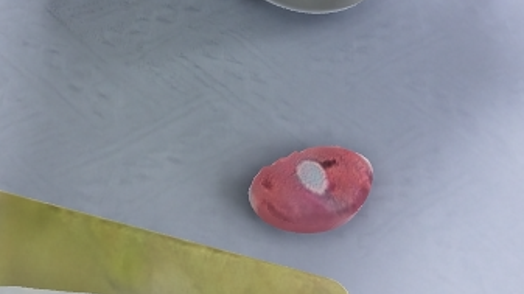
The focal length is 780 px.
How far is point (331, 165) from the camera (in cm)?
36.4
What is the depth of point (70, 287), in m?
0.240
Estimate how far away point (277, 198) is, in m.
0.350
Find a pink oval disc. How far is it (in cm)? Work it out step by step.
Position in the image: (307, 185)
Opposite edges: (248, 189), (369, 189)
Apparent size = 369 - 248 = 121 px
Actual size ≈ 5.8 cm
Distance = focal length · actual size / apparent size = 780 · 5.8 / 121 = 37.4 cm
